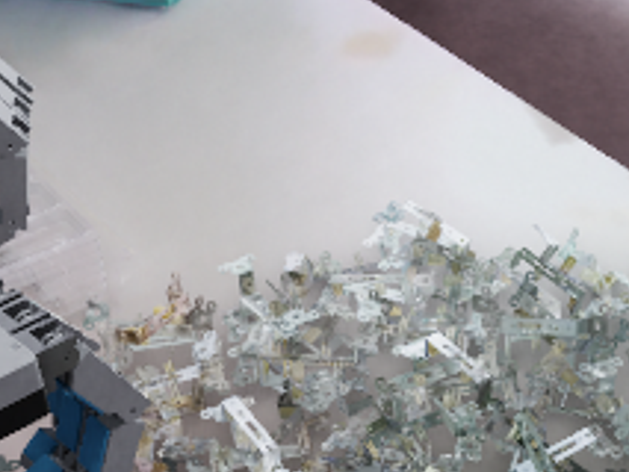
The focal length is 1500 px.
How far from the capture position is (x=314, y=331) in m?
1.195

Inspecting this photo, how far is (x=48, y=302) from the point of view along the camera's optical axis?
4.035 feet

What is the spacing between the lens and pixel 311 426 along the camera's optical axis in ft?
3.637

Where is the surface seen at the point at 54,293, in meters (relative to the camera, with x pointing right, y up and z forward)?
(-0.213, -0.048, 1.231)

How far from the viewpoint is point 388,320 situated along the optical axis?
1.192 meters

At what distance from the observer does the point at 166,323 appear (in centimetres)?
117.3

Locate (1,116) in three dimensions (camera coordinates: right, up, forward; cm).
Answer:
(-20.5, 7.8, 99.5)

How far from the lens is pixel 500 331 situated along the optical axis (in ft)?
3.842

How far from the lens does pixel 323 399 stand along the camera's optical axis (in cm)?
111.9

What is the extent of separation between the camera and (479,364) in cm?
114.9

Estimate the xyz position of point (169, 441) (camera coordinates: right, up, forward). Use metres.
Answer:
(-0.108, -0.154, 1.117)

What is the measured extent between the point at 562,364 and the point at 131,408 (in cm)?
39.8

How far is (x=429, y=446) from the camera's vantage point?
108.2 cm
